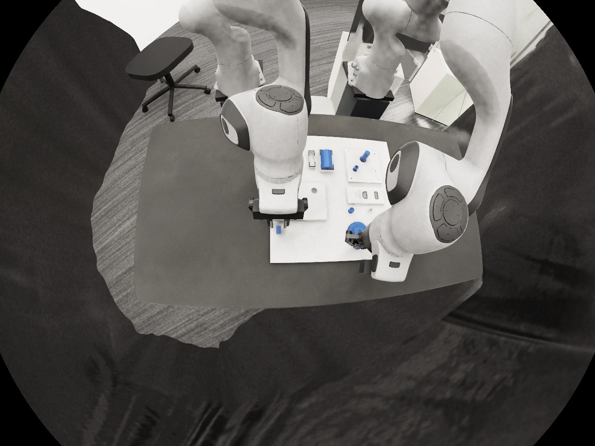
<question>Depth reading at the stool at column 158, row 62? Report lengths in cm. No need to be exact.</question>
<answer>approximately 103 cm</answer>
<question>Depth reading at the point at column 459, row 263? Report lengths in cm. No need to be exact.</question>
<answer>approximately 63 cm</answer>
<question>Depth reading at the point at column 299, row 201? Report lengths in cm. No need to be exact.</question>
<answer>approximately 40 cm</answer>
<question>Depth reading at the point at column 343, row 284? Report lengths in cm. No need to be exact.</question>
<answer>approximately 58 cm</answer>
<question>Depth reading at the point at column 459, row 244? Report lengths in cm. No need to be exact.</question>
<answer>approximately 64 cm</answer>
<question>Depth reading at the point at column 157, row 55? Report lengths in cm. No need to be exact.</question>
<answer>approximately 105 cm</answer>
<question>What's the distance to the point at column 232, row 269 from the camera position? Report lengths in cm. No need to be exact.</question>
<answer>approximately 57 cm</answer>
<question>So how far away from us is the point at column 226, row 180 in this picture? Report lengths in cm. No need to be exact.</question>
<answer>approximately 62 cm</answer>
